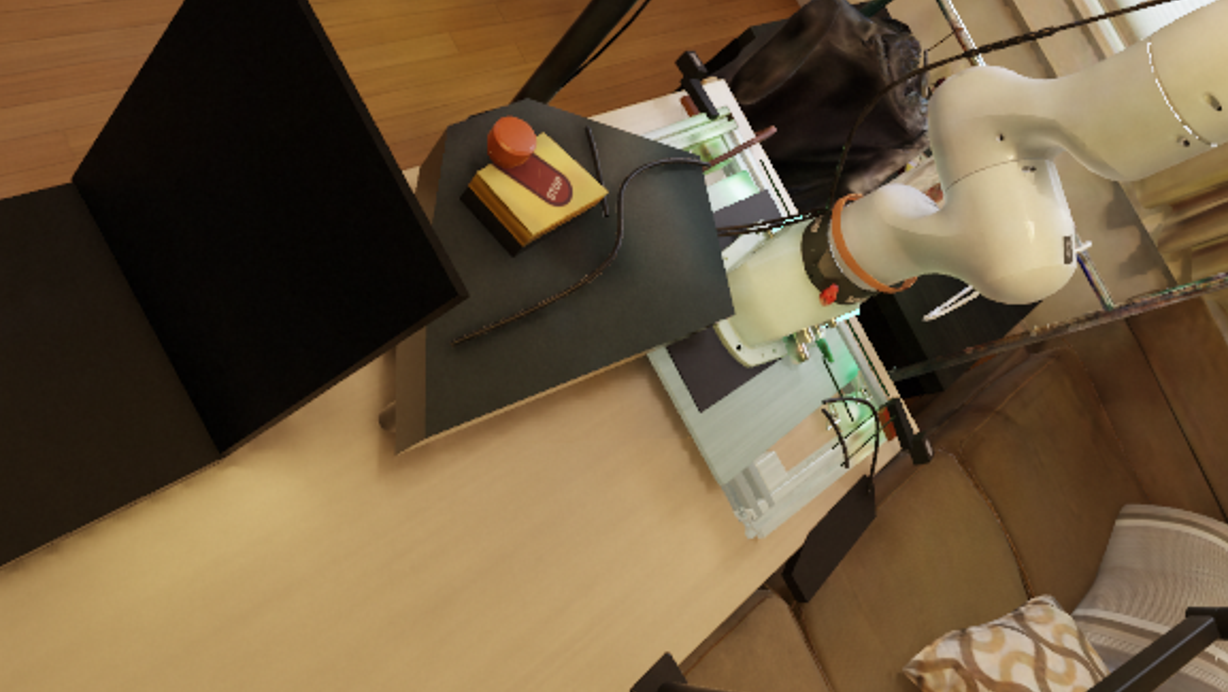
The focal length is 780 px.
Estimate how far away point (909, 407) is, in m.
2.246
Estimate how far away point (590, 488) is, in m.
0.856
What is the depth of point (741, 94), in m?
1.545
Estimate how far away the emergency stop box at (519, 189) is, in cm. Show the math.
Actual size ≈ 10.0 cm
Opposite edges: (484, 225), (560, 149)
Size in the image = √((560 − 484)² + (225 − 149)²) = 107 px
Distance from the camera = focal length × actual size / size in the image = 780 × 10.0 / 107 = 72.9 cm
